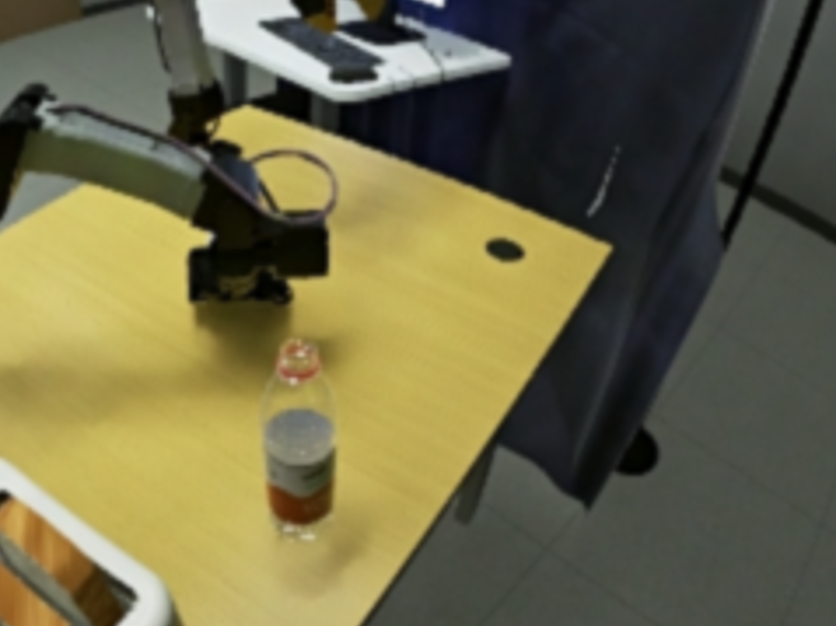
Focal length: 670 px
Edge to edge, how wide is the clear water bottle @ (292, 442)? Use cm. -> 5.6
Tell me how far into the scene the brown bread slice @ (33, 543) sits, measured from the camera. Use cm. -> 34.6
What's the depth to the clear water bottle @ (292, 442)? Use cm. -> 50.3
